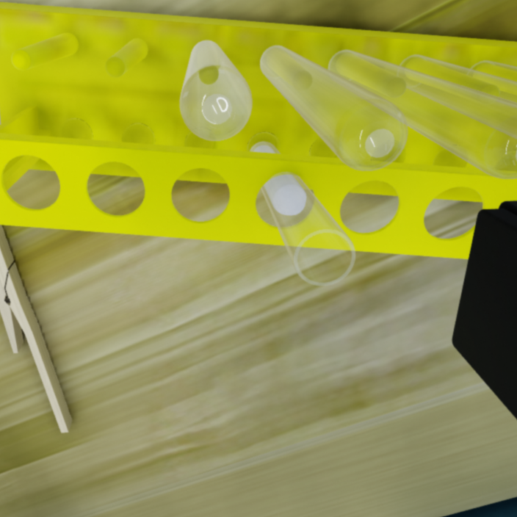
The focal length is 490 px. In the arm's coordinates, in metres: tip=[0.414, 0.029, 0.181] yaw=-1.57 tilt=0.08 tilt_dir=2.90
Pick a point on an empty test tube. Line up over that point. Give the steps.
Empty test tube: pixel (510, 136)
Spot straight below the gripper: (207, 85)
Gap right in the image ≈ 0.058 m
Gap up in the image ≈ 0.012 m, ignoring height (the point only appears below the landing spot because of the viewpoint)
Image right, in the arm's axes = (cos(yaw), sin(yaw)) = (cos(-1.57), sin(-1.57)) = (0.001, -1.000)
Image up, in the arm's axes = (-sin(yaw), cos(yaw)) = (1.000, 0.001)
Move = gap right * image right + gap up * image up = 0.058 * (0.001, -1.000) + 0.012 * (1.000, 0.001) = (0.012, -0.058) m
Goal = tip + move = (0.414, 0.029) + (0.012, -0.058) = (0.426, -0.029) m
Length of the move = sqrt(0.012^2 + (-0.058)^2) = 0.059 m
Lined up before the move (within 0.02 m)? 0.059 >= 0.02, so no
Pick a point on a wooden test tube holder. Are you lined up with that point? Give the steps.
Wooden test tube holder: pixel (14, 306)
Spot straight below the gripper: (207, 85)
Gap right in the image ≈ -0.121 m
Gap up in the image ≈ -0.127 m
Image right, in the arm's axes = (cos(yaw), sin(yaw)) = (cos(-1.57), sin(-1.57)) = (0.001, -1.000)
Image up, in the arm's axes = (-sin(yaw), cos(yaw)) = (1.000, 0.001)
Move = gap right * image right + gap up * image up = -0.121 * (0.001, -1.000) + (-0.127) * (1.000, 0.001) = (-0.127, 0.121) m
Goal = tip + move = (0.414, 0.029) + (-0.127, 0.121) = (0.287, 0.150) m
Length of the move = sqrt((-0.127)^2 + 0.121^2) = 0.175 m
Lined up (within 0.02 m)? 0.175 >= 0.02, so no
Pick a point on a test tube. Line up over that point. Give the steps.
Test tube: pixel (286, 202)
Spot straight below the gripper: (207, 85)
Gap right in the image ≈ 0.022 m
Gap up in the image ≈ -0.017 m
Image right, in the arm's axes = (cos(yaw), sin(yaw)) = (cos(-1.57), sin(-1.57)) = (0.001, -1.000)
Image up, in the arm's axes = (-sin(yaw), cos(yaw)) = (1.000, 0.001)
Move = gap right * image right + gap up * image up = 0.022 * (0.001, -1.000) + (-0.017) * (1.000, 0.001) = (-0.017, -0.022) m
Goal = tip + move = (0.414, 0.029) + (-0.017, -0.022) = (0.397, 0.007) m
Length of the move = sqrt((-0.017)^2 + (-0.022)^2) = 0.028 m
Lined up before the move (within 0.02 m)? 0.028 >= 0.02, so no
